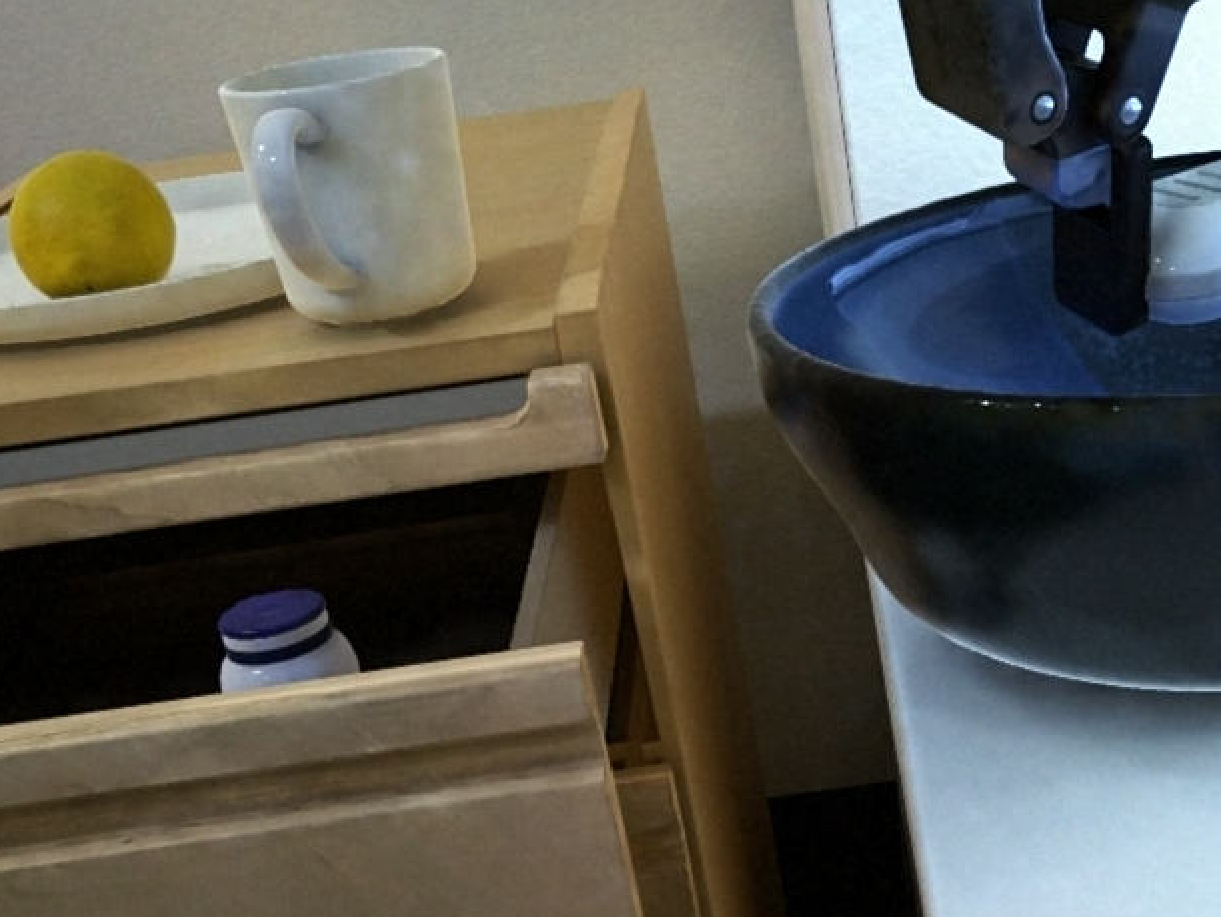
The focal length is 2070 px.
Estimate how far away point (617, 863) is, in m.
0.707
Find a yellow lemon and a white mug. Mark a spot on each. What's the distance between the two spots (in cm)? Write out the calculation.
Yellow lemon: at (81, 221), depth ≈ 87.4 cm
White mug: at (377, 155), depth ≈ 82.1 cm
Offset in the image plane ≈ 14.0 cm
Depth offset = 87.4 - 82.1 = 5.3 cm
Total distance = sqrt(offset in the image plane^2 + depth offset^2) = sqrt(14.0^2 + 5.3^2) = 15.0 cm
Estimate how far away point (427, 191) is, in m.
0.840
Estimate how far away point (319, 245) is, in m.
0.800
